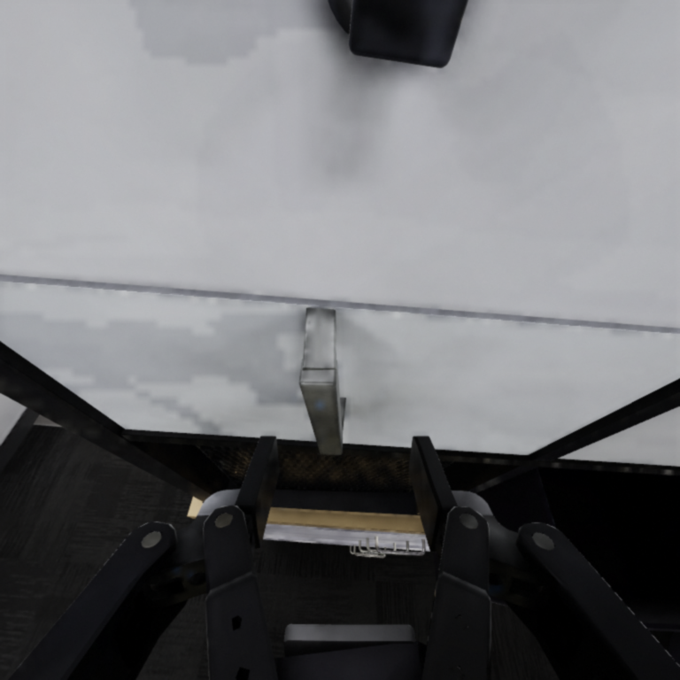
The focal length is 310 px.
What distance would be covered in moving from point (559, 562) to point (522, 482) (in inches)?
10.10

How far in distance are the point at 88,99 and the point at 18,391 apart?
19.9cm

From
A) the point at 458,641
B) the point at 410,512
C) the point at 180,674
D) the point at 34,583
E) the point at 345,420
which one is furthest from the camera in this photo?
the point at 34,583

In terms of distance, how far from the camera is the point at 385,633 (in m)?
0.069

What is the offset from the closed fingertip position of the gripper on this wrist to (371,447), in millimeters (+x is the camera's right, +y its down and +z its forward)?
(24, 39, 108)

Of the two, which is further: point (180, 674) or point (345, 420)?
point (180, 674)

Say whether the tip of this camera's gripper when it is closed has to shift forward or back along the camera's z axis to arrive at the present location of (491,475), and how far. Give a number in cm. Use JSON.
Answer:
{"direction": "forward", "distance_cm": 16.8}

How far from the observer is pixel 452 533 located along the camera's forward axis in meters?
0.088

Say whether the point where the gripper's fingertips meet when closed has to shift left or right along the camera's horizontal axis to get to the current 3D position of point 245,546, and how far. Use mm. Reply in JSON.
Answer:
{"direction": "left", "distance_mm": 28}

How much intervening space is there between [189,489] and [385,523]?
13.66 inches

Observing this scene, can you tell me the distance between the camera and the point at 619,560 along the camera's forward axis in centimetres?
51.9

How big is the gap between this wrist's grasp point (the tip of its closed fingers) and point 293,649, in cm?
7.8

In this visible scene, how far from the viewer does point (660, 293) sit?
4.11 inches

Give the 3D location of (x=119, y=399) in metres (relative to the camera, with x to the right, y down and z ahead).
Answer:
(-0.142, 0.039, 0.198)

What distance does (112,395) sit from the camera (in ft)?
0.634

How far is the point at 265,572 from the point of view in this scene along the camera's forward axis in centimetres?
117.9

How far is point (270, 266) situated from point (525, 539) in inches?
4.38

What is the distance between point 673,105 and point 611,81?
0.016 m

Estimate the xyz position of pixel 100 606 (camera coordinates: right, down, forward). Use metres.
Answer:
(-0.056, 0.062, 0.071)

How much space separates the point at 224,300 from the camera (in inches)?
4.62

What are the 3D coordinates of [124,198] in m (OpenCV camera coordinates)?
(-0.060, -0.039, 0.085)

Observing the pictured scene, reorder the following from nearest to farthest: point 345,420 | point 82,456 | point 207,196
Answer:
point 207,196, point 345,420, point 82,456

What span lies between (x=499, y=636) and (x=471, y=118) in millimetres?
1637

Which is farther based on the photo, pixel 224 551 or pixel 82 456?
pixel 82 456

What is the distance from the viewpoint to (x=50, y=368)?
6.62 inches

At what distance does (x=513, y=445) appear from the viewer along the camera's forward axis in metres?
0.237

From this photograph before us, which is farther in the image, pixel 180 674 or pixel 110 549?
pixel 110 549
